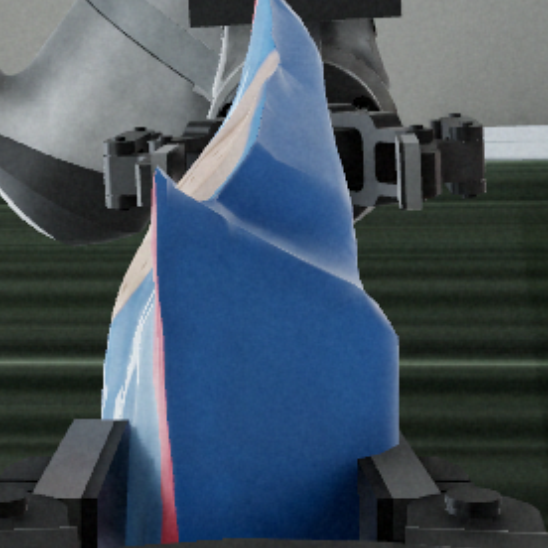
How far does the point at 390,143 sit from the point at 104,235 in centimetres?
23.4

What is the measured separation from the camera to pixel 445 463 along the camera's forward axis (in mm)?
160

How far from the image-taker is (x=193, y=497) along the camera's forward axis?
5.30 inches

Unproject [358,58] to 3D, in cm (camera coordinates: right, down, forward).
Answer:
(3.8, -9.7, 59.3)

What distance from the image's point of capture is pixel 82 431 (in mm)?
157

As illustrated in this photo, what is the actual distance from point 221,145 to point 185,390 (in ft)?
0.312

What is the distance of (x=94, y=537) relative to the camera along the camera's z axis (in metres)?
0.131

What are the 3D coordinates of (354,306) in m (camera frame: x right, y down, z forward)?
(0.009, 0.004, 0.149)

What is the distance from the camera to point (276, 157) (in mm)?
195

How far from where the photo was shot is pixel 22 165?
65.3 cm

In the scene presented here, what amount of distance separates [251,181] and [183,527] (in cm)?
6.7

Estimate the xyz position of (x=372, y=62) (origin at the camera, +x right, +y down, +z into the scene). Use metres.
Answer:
(0.044, -0.094, 0.588)

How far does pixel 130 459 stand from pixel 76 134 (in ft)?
1.639

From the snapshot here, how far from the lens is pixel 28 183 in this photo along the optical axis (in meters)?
0.652

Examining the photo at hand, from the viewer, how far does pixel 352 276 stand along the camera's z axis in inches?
7.35

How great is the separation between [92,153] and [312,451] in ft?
1.713

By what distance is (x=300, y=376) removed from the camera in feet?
0.472

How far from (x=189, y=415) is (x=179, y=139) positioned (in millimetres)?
343
